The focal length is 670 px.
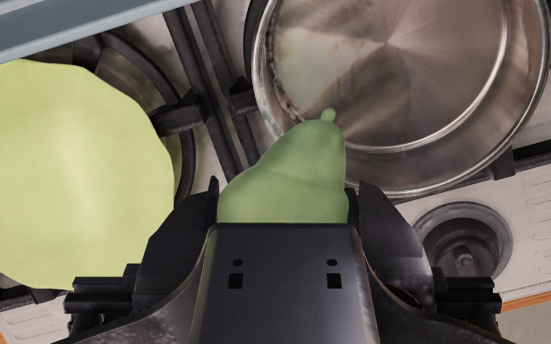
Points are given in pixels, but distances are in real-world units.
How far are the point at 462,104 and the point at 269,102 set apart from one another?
78 mm

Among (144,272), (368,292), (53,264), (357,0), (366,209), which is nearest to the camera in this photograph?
(368,292)

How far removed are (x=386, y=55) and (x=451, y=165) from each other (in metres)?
0.047

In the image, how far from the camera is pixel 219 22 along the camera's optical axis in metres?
0.266

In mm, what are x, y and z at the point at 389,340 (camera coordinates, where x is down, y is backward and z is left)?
(34, -136, -23)

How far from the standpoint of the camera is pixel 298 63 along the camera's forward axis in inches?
9.89

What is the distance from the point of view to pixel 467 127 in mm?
258

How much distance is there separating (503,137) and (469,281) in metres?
0.089

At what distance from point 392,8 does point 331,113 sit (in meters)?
0.077

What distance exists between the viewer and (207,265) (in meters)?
0.115

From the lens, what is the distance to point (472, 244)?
29.2 cm

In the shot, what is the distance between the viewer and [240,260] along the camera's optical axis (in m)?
0.115

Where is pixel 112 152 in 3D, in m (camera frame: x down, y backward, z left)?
(-0.008, -0.266, 0.064)

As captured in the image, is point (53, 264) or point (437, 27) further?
point (53, 264)

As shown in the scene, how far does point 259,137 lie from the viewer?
0.939 ft

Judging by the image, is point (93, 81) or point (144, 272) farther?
point (93, 81)

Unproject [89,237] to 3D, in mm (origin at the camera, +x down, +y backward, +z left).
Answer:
(27, -279, 77)

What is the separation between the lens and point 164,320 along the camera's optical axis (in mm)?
134

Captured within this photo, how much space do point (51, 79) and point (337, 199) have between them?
12.6 centimetres

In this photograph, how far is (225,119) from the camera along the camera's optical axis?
283 millimetres

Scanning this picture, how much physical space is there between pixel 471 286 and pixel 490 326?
13 millimetres

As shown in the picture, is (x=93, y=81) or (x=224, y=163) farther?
(x=224, y=163)

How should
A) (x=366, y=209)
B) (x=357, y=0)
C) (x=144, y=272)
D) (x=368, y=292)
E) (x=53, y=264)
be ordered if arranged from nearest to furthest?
(x=368, y=292)
(x=144, y=272)
(x=366, y=209)
(x=357, y=0)
(x=53, y=264)
